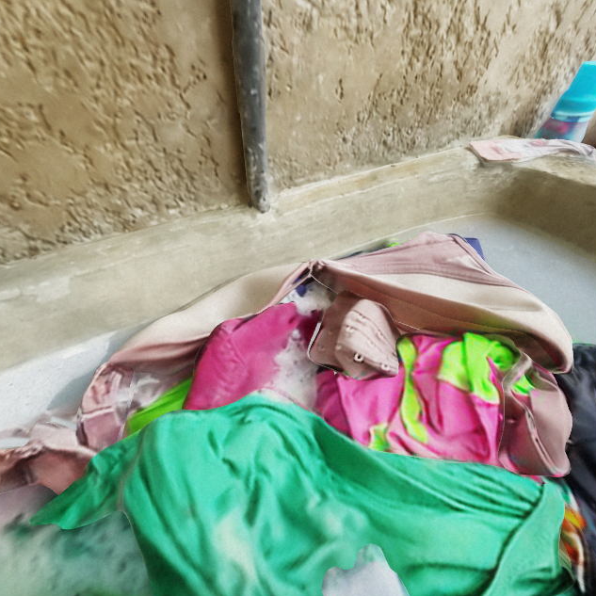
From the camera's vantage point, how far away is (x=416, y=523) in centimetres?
14.1

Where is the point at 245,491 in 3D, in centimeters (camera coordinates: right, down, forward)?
(-2.9, 10.5, 15.7)

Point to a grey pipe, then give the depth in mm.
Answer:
[251,20], 224 mm

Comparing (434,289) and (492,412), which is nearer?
(492,412)

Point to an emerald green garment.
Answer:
(268, 528)

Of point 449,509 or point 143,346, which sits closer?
point 449,509

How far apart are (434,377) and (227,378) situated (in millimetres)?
139

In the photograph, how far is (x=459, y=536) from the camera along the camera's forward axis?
14.2 cm

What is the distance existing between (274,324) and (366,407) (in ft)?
0.34

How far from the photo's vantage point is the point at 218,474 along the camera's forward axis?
15.2 cm

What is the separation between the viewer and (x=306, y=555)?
0.445 feet

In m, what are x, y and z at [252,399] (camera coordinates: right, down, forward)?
(-0.030, 0.066, 0.189)

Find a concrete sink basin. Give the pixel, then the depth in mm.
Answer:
[550, 195], 413 mm

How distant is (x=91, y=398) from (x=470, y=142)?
570 millimetres

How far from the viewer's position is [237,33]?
0.23 m

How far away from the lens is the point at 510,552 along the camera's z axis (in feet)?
0.48

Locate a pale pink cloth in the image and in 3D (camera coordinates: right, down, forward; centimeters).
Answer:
[529,147], at (32.5, -21.1, 45.7)

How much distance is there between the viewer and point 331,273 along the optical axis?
0.28 meters

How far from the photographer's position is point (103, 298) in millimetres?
273

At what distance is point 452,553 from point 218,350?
6.79 inches

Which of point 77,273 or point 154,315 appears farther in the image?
point 154,315
